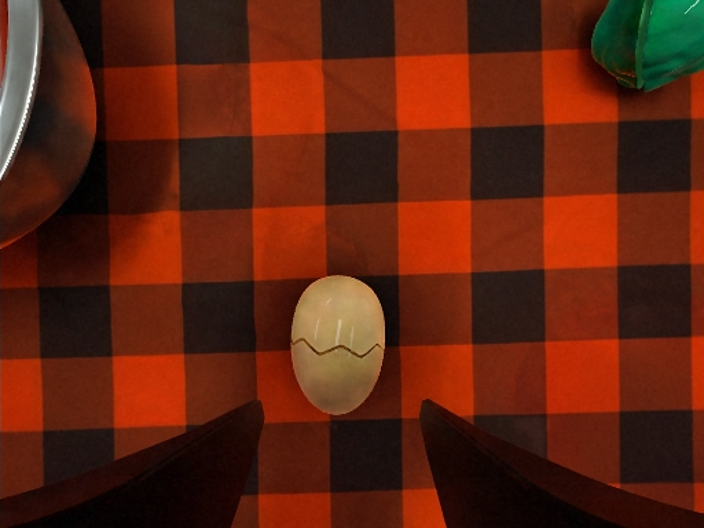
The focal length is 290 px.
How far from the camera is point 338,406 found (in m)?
0.123

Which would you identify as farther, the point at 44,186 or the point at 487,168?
the point at 487,168

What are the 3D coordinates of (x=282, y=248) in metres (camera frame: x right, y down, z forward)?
(-0.039, -0.009, 0.162)

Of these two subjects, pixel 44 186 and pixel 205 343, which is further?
pixel 205 343

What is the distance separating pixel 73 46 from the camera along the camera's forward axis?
0.390 ft

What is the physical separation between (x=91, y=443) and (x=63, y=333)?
0.064 m

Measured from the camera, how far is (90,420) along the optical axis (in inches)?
6.43

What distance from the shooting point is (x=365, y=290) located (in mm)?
129

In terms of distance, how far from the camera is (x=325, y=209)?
6.36 inches

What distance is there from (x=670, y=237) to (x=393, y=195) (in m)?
0.155

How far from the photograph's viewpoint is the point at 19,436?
16.4 cm

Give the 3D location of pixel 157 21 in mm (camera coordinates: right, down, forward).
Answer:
(-108, -135, 161)

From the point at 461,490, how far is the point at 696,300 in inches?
7.47

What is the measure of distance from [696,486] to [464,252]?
0.605ft

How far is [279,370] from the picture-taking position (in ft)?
0.534

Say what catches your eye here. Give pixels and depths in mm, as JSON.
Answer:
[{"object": "egg", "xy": [349, 387], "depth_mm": 119}]

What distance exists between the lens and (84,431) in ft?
0.536
